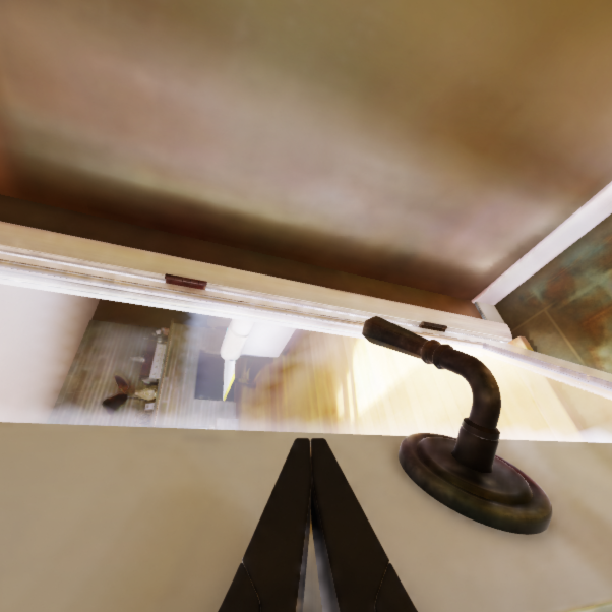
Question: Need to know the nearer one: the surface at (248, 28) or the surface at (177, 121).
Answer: surface at (248, 28)

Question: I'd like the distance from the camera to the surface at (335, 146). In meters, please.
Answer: 0.711

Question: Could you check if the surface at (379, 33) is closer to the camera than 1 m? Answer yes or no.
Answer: Yes

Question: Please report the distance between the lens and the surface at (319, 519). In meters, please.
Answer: 0.068

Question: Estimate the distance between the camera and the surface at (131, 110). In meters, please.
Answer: 0.613

